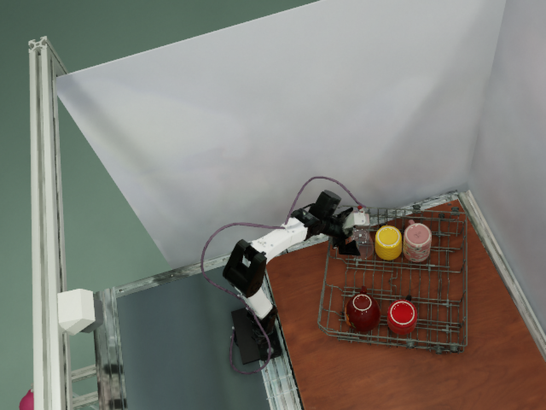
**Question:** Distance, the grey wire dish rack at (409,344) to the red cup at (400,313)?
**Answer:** Roughly 0.10 meters.

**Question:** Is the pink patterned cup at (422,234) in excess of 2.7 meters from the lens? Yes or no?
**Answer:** No.

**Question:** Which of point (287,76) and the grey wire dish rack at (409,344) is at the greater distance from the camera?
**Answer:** The grey wire dish rack at (409,344).

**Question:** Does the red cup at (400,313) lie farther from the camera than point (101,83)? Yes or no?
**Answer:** Yes.

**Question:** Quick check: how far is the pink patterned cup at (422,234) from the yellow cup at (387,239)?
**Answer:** Roughly 0.11 meters.

